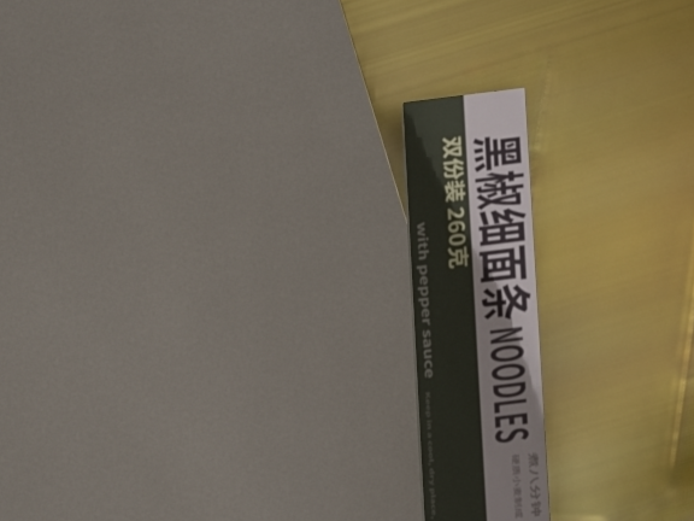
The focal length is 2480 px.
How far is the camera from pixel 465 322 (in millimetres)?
1217

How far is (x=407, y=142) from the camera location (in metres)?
1.233

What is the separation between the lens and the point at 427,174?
1230mm

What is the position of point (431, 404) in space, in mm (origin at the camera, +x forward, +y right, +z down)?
(1210, 41, 70)

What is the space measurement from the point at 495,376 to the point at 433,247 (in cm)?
7.1

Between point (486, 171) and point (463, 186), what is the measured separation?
1.4 centimetres

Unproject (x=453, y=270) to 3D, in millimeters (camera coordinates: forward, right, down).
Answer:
(1221, 53, 5)

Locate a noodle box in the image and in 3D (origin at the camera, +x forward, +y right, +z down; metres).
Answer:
(492, 199), at (1.227, 0.072, -0.030)

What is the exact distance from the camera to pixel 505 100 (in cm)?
123.6

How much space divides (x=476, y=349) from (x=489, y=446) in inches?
1.90

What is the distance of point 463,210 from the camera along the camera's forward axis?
1.226m

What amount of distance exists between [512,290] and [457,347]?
1.56 inches

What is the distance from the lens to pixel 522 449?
3.956 feet

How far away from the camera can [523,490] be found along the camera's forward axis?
1203mm

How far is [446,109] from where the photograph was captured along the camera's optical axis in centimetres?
123.5
